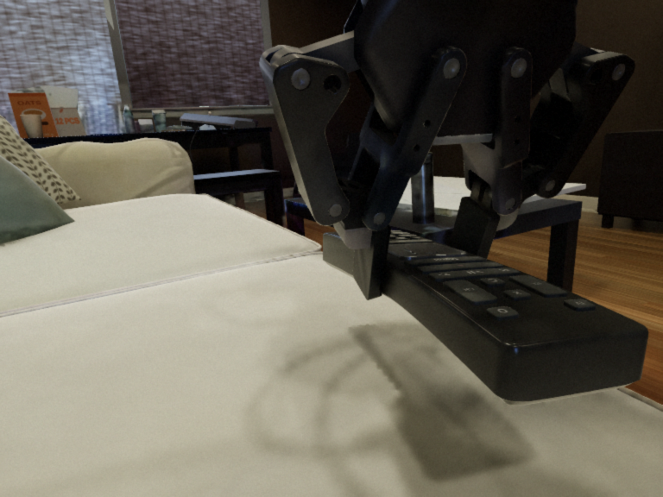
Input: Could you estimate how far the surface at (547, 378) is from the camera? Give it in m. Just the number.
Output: 0.108
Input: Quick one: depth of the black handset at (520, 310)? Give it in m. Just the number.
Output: 0.124
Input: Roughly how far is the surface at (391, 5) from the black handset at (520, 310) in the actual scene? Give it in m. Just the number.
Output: 0.097
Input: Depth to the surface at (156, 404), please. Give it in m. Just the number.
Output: 0.232
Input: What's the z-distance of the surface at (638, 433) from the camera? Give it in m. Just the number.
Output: 0.189
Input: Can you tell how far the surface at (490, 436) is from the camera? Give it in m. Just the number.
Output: 0.184
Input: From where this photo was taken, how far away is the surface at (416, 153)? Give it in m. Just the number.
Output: 0.145
